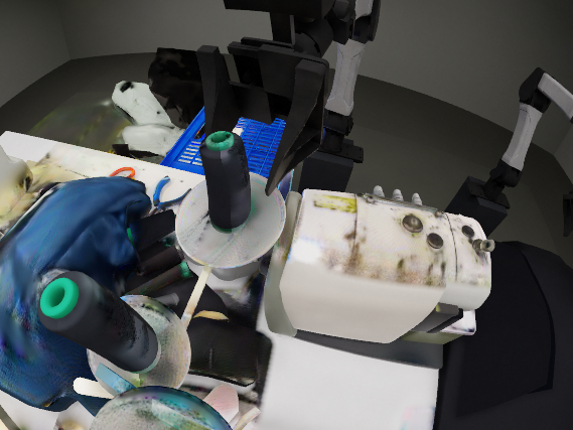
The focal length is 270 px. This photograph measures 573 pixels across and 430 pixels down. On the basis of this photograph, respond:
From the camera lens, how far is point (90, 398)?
26.3cm

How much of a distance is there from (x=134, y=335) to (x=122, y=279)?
1.026ft

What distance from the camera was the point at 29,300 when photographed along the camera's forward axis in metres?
0.259

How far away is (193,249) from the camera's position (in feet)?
0.894

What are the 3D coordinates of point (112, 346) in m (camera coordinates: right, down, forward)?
(-0.120, 0.095, 0.146)

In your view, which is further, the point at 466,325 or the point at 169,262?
the point at 169,262

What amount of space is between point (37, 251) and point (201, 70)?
391 mm

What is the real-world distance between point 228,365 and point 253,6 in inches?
17.73

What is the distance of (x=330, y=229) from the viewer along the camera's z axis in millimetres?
302

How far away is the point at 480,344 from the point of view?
0.366m

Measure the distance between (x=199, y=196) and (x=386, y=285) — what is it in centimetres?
24.1

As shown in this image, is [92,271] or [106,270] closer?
[92,271]

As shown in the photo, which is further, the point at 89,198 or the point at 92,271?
the point at 89,198

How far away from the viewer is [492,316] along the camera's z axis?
0.396m

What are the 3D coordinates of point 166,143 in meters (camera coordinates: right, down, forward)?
(-0.833, -0.502, 1.711)

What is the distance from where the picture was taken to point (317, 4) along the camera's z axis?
0.158m

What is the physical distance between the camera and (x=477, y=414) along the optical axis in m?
0.295
